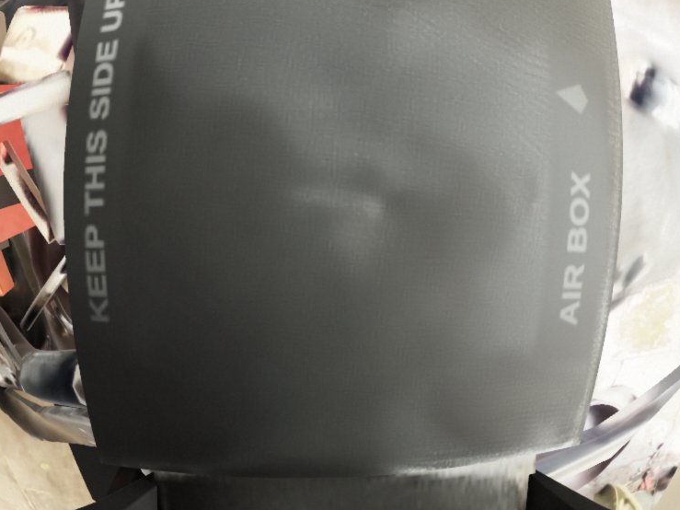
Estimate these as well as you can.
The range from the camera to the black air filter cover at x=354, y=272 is 7 cm.
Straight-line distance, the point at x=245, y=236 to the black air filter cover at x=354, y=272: 2 cm.
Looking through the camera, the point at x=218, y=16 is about 7 cm away.
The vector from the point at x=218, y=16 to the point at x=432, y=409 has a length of 9 cm.
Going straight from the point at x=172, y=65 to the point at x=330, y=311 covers 5 cm.
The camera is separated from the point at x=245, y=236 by 7 cm.
